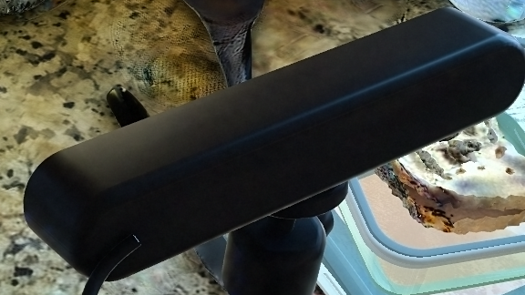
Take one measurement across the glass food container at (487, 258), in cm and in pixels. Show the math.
True span ≈ 10.2 cm
Edges: (343, 219), (515, 279)
Span in the image = √((515 − 343)² + (279 − 219)²) = 182 px
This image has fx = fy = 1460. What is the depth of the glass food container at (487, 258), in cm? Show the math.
Distance = focal length × true span / span in the image = 1460 × 10.2 / 182 = 81.8 cm
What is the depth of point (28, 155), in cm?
88.4
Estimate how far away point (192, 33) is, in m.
0.978
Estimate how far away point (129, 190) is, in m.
0.404
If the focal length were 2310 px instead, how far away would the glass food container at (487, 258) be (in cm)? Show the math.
Distance = focal length × true span / span in the image = 2310 × 10.2 / 182 = 129.5 cm
